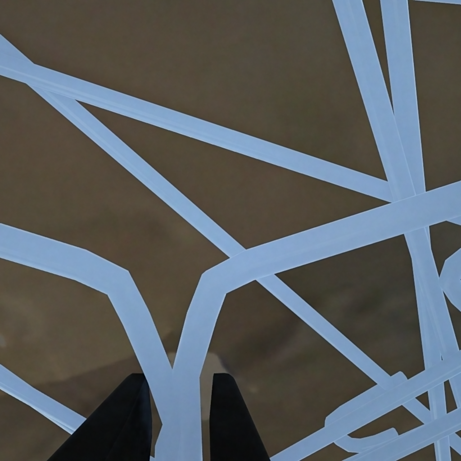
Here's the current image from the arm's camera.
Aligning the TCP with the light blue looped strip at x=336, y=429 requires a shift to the right.
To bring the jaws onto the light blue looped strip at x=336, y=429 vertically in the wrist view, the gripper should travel 4.5 cm down.
